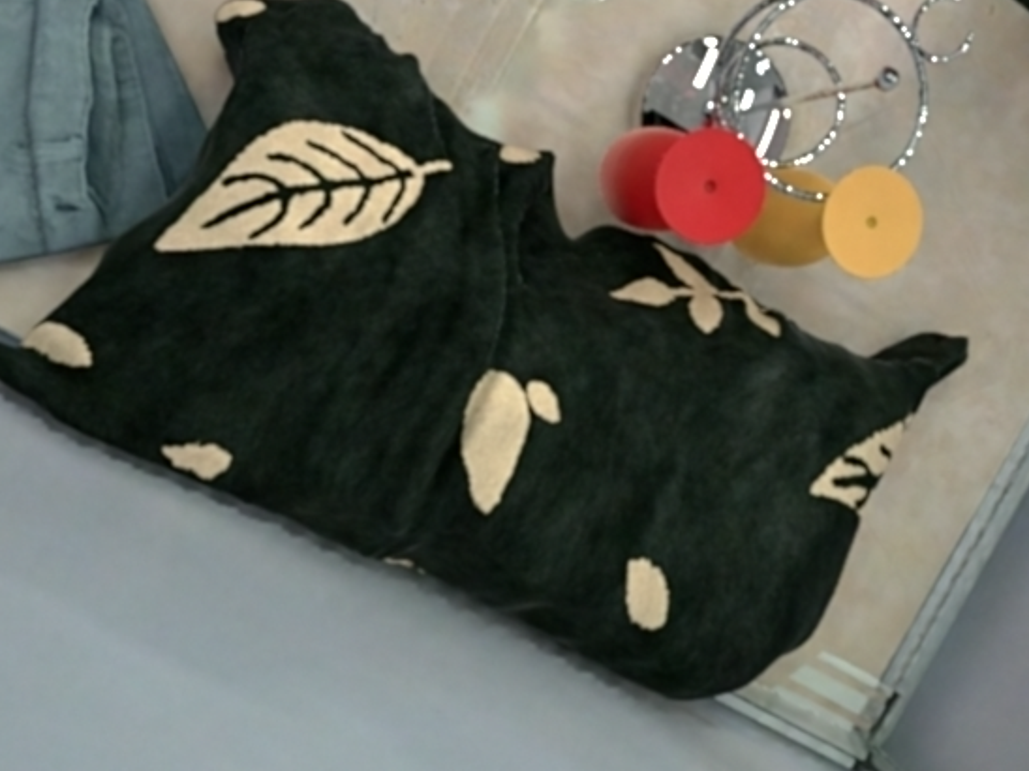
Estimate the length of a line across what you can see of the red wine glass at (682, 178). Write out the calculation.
Real size ≈ 7.0 cm
Edges: (682, 133), (682, 238)
Size in pixels = 238 − 133 = 105 px
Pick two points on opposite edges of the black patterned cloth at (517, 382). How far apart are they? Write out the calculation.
Real size ≈ 57.3 cm
Edges: (171, 195), (846, 560)
Size in pixels = √((846 − 171)² + (560 − 195)²) = 767 px
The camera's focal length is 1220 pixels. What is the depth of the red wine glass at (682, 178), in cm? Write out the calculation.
Depth = focal length × real size ÷ size in pixels = 1220 × 7.0 ÷ 105 = 81.3 cm
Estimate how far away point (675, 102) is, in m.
1.039
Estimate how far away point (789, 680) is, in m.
1.162
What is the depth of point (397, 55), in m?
0.914
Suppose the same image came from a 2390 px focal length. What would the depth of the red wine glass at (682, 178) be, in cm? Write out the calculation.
Depth = focal length × real size ÷ size in pixels = 2390 × 7.0 ÷ 105 = 159.3 cm
